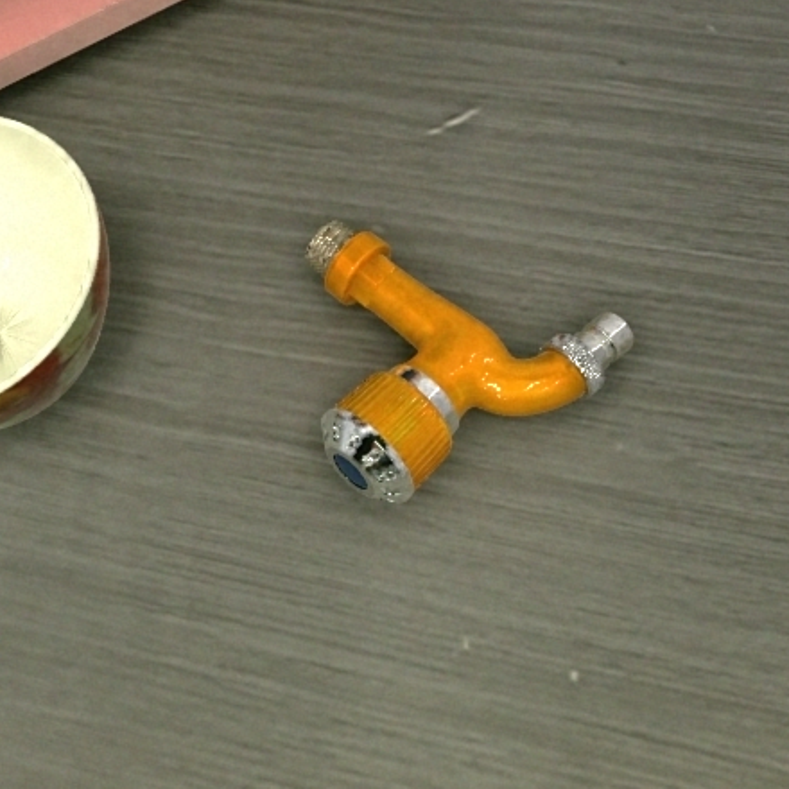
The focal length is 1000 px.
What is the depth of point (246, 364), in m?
0.37
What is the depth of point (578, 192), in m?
0.39
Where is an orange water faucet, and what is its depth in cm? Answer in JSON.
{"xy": [388, 458], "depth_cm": 31.2}
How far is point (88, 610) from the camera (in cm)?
34.3
